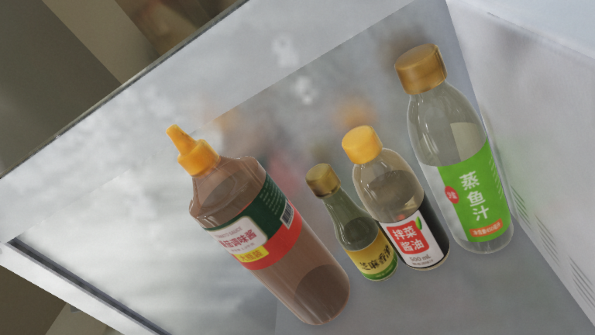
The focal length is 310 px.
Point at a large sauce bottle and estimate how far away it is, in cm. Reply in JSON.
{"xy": [307, 287], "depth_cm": 33.8}
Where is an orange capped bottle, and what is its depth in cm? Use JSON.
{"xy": [391, 188], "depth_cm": 28.9}
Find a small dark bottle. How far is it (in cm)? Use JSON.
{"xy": [362, 233], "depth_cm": 33.4}
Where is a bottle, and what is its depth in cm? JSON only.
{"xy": [463, 196], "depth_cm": 28.8}
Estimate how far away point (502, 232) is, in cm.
31.4
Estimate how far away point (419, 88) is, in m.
0.246
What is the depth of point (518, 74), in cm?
16.3
